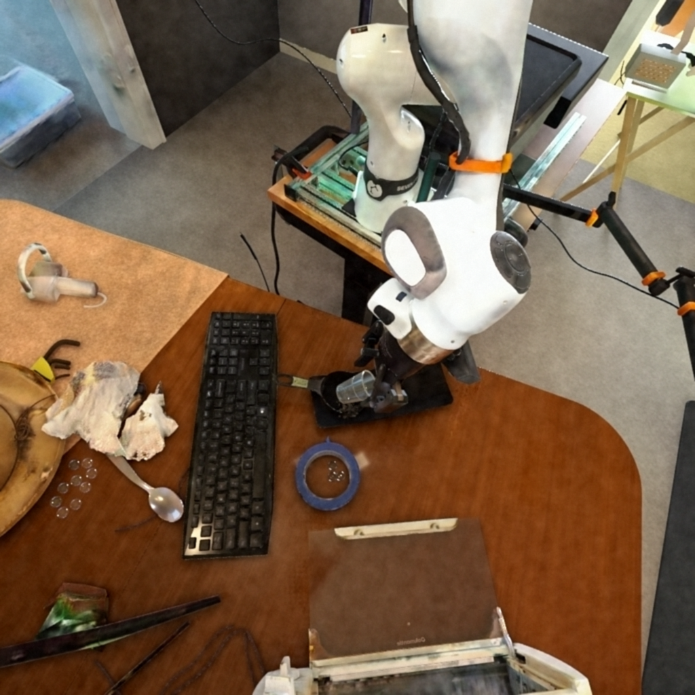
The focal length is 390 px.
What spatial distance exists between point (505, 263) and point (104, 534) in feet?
2.285

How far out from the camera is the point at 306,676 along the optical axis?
50.2 cm

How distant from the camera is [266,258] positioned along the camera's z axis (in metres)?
1.853

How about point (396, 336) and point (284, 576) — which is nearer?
point (396, 336)

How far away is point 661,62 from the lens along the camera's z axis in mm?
1486

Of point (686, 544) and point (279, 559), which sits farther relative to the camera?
point (686, 544)

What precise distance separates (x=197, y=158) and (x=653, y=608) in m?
2.746

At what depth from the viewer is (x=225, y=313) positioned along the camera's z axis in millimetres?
794

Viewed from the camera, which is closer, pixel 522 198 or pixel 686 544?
pixel 522 198

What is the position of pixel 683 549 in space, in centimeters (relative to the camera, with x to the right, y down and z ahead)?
(117.8, 70.7, 137.9)

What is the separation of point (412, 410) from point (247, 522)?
1.106 feet

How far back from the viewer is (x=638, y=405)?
1.638 m

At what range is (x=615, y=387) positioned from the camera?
1.670 metres

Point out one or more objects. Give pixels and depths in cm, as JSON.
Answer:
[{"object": "black keyboard", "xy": [235, 389], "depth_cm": 72.6}, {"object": "blue tape roll", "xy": [328, 504], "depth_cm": 63.5}, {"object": "long dark strip", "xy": [132, 626], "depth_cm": 53.5}, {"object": "crumpled whitish sheet", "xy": [91, 417], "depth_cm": 67.0}, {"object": "silver spoon", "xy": [161, 504], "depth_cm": 64.0}]

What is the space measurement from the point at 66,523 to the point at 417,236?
0.683m

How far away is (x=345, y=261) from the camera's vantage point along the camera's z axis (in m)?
1.083

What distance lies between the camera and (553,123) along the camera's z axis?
4.021 feet

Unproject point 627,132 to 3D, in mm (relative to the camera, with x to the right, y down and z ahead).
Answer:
(1209, -930, 1700)
